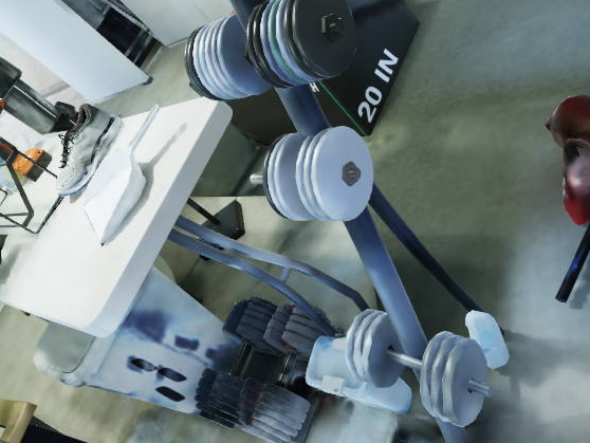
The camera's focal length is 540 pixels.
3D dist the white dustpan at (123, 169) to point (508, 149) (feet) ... 4
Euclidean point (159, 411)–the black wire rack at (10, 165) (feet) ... 4
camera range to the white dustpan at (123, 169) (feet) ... 5
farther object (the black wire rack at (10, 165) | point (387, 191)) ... point (387, 191)
